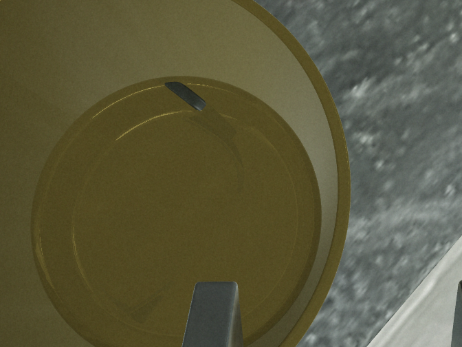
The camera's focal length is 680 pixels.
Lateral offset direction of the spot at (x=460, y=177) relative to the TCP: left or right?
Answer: Right.
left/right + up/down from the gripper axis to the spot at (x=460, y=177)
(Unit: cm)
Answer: 4.7 cm right, 5.0 cm down.
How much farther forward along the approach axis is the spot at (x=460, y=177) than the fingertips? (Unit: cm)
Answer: About 12.3 cm.
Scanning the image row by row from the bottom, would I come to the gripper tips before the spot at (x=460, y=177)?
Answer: Yes.
